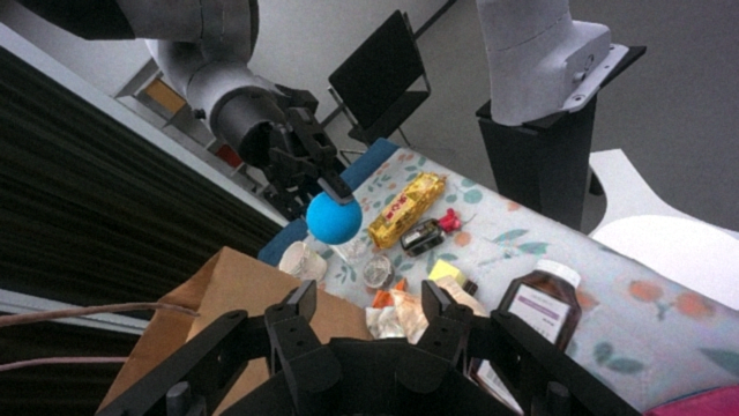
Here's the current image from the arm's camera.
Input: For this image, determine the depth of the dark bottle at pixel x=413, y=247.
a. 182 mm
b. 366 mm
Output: b.
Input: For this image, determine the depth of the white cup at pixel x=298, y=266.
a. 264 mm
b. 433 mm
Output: b.
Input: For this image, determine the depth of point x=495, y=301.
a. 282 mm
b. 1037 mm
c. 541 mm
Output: a.
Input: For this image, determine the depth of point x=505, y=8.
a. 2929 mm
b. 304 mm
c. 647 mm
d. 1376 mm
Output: b.
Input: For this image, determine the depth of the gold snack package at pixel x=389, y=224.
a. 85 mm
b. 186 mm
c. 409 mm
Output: c.
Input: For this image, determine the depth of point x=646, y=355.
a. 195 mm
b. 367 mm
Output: a.
